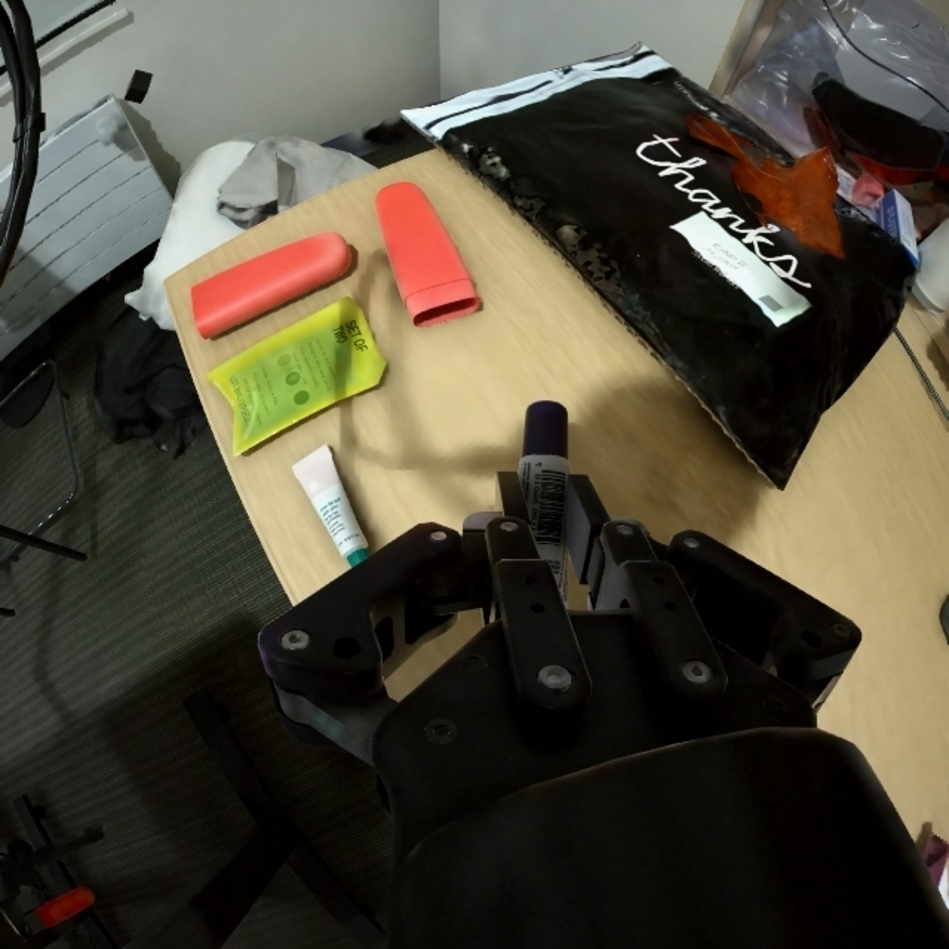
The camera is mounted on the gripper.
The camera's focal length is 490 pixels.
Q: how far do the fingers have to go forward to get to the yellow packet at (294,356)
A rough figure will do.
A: Roughly 11 centimeters ahead of the tips.
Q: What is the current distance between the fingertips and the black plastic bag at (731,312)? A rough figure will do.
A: roughly 19 centimeters
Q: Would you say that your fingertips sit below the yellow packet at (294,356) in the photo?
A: Yes.
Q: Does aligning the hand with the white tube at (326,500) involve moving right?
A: no
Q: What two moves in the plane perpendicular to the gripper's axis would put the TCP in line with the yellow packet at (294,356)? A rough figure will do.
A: That's 12 centimeters to the left and 3 centimeters up.
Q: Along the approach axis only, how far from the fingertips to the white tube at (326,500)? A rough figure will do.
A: About 6 centimeters, forward only.
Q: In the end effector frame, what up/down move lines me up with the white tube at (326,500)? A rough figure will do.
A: Move 3 centimeters down.
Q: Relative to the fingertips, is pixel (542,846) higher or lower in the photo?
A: Pixel (542,846) is lower in the photo.
